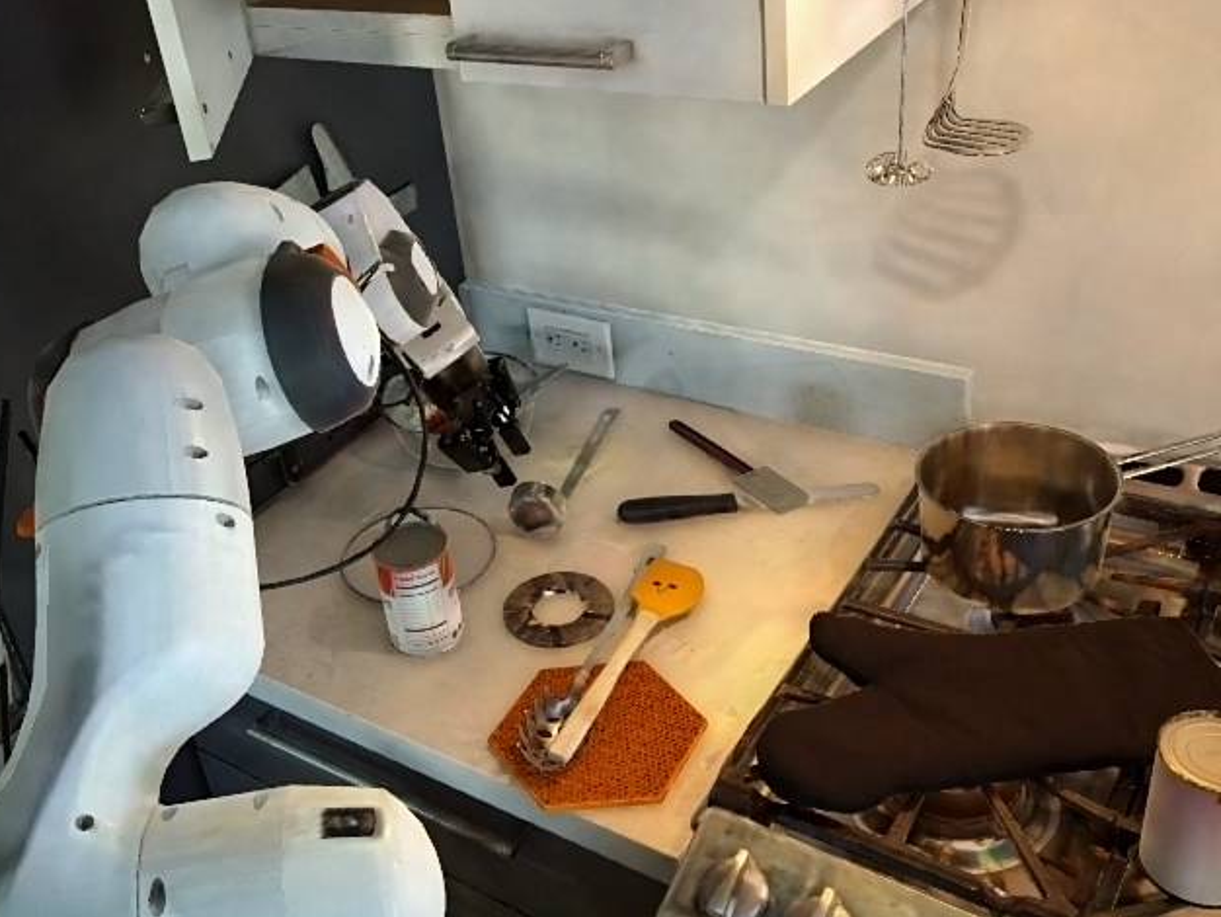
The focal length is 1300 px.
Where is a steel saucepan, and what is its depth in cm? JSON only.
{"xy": [1024, 551], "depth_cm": 109.9}
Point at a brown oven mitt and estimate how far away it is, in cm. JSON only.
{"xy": [933, 730], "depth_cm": 100.1}
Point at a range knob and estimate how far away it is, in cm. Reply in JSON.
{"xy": [724, 898], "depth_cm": 94.8}
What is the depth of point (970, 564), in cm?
113.5
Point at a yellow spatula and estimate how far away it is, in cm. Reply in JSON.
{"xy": [654, 599], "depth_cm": 127.3}
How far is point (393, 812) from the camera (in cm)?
59.9
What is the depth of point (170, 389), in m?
0.664
